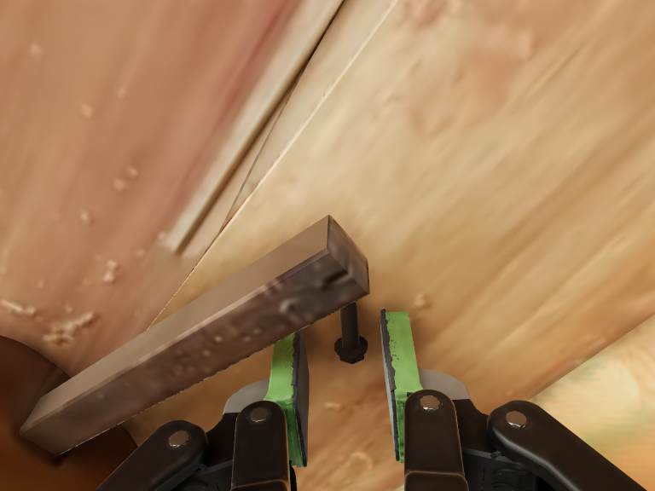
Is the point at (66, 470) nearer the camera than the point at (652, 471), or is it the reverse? The nearer one is the point at (652, 471).
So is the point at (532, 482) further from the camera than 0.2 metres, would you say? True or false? false
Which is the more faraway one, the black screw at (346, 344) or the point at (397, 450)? It's the black screw at (346, 344).
